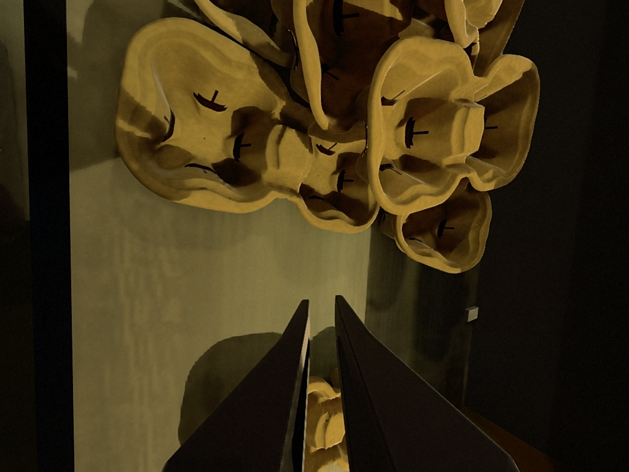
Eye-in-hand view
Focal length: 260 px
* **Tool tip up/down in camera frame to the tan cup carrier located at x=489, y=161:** Up.
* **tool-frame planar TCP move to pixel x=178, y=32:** Left by 8.2 centimeters and up by 11.4 centimeters.
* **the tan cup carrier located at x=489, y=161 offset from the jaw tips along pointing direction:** 19.6 centimeters.
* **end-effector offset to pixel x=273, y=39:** Left by 3.7 centimeters, up by 12.3 centimeters and forward by 18.9 centimeters.
